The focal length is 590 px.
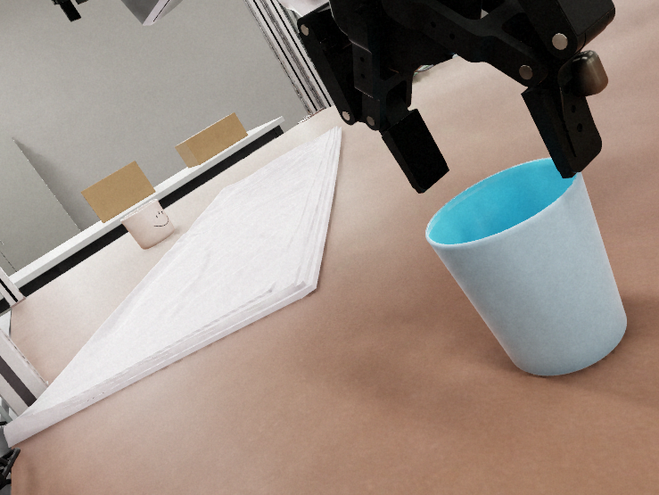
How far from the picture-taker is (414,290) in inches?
16.77

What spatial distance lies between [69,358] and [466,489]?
700mm

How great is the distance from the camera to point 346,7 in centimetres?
25.5

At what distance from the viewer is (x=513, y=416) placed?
0.857ft

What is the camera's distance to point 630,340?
26.1cm

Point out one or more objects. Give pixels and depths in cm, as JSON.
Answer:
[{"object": "white folded cloth", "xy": [283, 246], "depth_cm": 68.0}, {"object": "white mug", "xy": [149, 216], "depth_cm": 130.9}, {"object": "cup", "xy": [540, 311], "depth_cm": 24.9}]

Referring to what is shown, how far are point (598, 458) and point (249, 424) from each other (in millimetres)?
228

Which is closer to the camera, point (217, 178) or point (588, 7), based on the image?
point (588, 7)

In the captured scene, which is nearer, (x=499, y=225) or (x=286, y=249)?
(x=499, y=225)

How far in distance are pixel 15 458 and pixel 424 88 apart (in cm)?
103.6

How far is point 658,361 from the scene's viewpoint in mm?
241

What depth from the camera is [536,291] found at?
0.800ft

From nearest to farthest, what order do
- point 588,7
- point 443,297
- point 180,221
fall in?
point 588,7 → point 443,297 → point 180,221

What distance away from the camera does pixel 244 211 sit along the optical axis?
1013mm

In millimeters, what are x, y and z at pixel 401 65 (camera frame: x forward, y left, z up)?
(252, -31, 79)

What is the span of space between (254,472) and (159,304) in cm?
45.4

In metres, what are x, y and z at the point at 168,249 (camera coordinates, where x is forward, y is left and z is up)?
(1.190, 0.320, -0.003)

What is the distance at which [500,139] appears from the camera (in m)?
0.639
